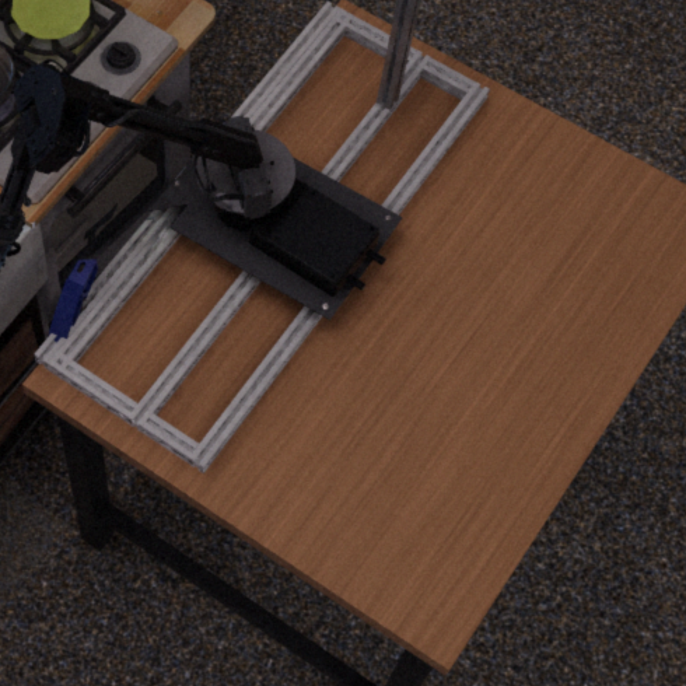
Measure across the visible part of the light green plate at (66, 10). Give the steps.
Real size ~ 9.4 cm
Opposite edges: (12, 7), (89, 7)
Size in the image = 89 - 12 = 77 px
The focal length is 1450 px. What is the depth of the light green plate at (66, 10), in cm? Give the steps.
Depth = focal length * real size / size in the image = 1450 * 9.4 / 77 = 177.0 cm
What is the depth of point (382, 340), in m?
1.637
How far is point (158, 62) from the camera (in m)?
1.793
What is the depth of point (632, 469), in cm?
212.8
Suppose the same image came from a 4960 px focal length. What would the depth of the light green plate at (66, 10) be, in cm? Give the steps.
Depth = focal length * real size / size in the image = 4960 * 9.4 / 77 = 605.5 cm
